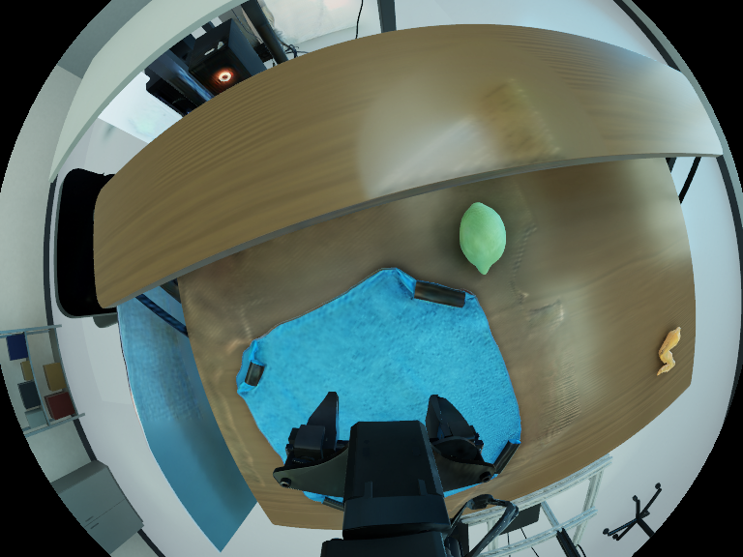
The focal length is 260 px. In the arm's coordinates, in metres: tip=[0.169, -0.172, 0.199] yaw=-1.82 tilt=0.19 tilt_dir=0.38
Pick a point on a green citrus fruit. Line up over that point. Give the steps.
Green citrus fruit: at (491, 235)
Where the gripper would land: (389, 361)
Offset right in the picture ≈ 0.089 m
Offset up in the picture ≈ 0.118 m
Picture right, in the arm's axes = (cos(yaw), sin(yaw)) = (cos(-1.82), sin(-1.82)) = (-0.247, -0.969)
Picture up, in the arm's axes = (-sin(yaw), cos(yaw)) = (0.969, -0.247)
Move = offset right × picture right + offset up × picture up = 0.089 × (-0.247, -0.969) + 0.118 × (0.969, -0.247) = (0.092, -0.115) m
New position = tip + move = (0.169, -0.172) + (0.092, -0.115) = (0.261, -0.287) m
Distance to move = √(0.092² + (-0.115)²) = 0.147 m
Lined up before the move (within 0.02 m)? 0.147 ≥ 0.02, so no
